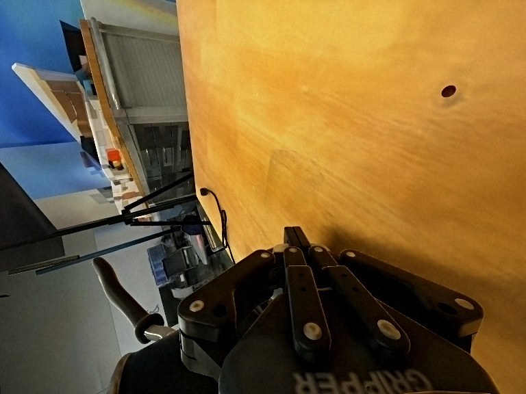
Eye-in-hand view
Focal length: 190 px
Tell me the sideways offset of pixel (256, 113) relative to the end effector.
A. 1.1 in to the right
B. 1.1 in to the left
B.

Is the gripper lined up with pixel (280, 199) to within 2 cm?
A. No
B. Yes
B.

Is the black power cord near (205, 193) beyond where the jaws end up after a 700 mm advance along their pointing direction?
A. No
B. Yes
A.

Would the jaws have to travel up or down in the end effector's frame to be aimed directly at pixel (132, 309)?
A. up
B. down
B.

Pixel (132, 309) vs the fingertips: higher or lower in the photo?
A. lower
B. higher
A.

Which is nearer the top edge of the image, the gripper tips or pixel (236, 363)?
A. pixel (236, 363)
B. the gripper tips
B.

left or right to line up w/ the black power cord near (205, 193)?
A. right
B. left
B.

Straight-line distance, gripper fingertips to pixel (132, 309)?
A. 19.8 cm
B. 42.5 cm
A.

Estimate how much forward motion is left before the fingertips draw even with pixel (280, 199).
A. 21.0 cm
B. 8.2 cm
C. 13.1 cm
B.

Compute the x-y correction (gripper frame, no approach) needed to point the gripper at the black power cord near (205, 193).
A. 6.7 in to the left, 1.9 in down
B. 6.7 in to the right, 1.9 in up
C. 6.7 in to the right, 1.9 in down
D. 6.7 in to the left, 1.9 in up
A.

